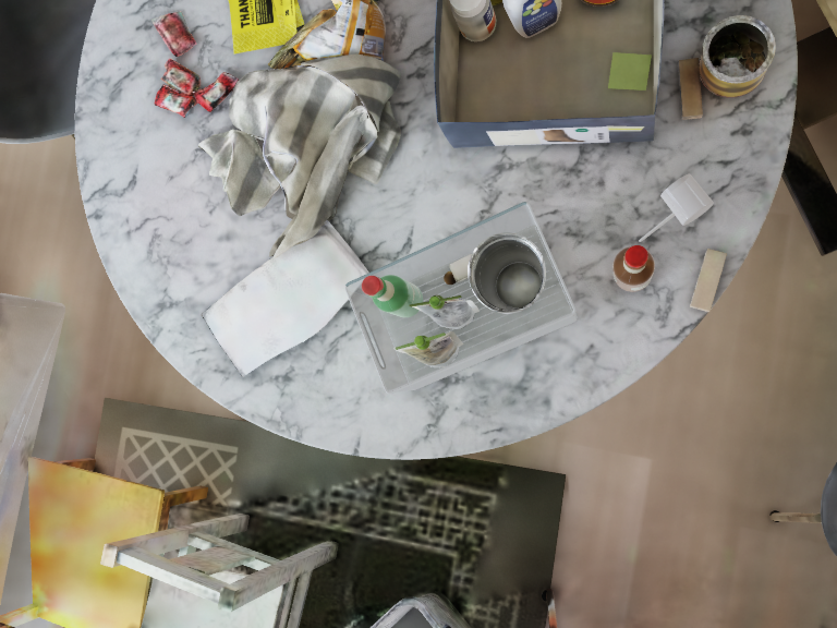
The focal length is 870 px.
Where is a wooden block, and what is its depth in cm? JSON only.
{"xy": [708, 274], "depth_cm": 109.8}
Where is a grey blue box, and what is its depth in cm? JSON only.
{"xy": [524, 86], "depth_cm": 118.7}
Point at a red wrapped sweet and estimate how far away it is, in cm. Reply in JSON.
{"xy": [185, 76], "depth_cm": 130.0}
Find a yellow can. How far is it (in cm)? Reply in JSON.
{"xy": [741, 51], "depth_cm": 110.8}
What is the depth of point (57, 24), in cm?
174.0
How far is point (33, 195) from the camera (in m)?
2.23
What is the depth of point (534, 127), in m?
1.09
